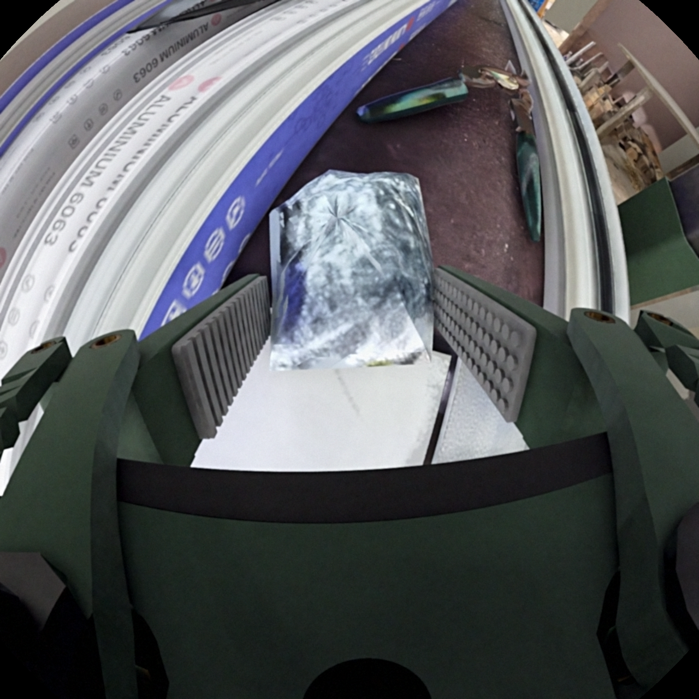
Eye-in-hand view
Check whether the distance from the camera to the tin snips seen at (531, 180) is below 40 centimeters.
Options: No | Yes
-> Yes
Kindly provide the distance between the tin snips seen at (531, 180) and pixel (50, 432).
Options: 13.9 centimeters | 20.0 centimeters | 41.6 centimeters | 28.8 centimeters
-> 28.8 centimeters
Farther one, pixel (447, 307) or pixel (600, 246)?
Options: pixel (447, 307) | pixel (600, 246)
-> pixel (600, 246)
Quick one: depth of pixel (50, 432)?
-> 1.8 centimeters
